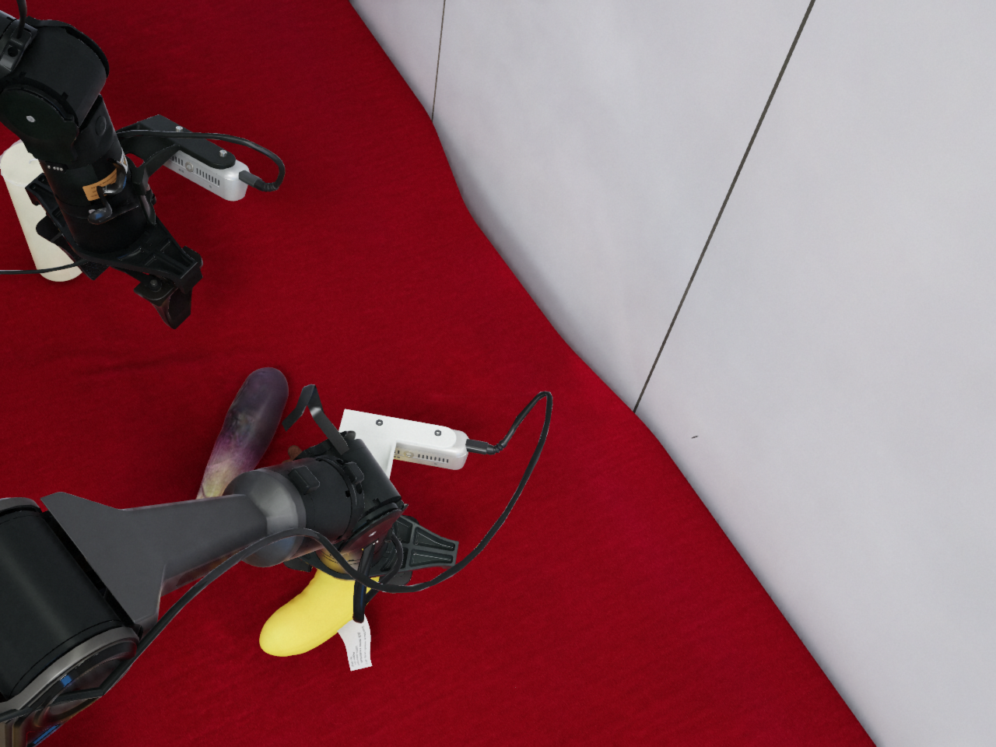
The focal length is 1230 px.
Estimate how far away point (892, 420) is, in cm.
85.9
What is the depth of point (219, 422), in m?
1.136
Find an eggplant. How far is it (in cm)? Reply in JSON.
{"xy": [231, 445], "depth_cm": 107.6}
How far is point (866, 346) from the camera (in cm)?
85.0
